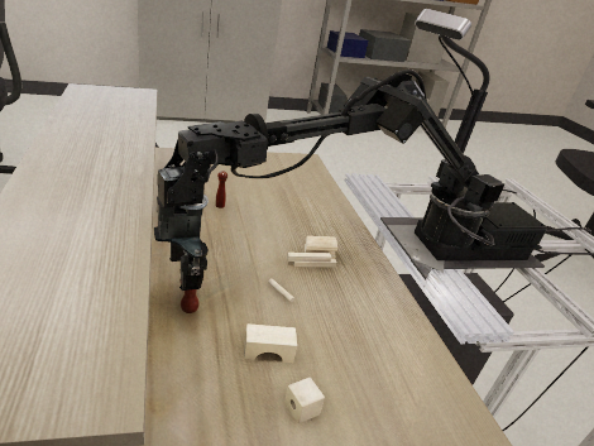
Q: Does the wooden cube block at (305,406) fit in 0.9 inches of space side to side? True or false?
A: False.
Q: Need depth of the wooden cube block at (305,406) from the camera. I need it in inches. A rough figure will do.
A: 18
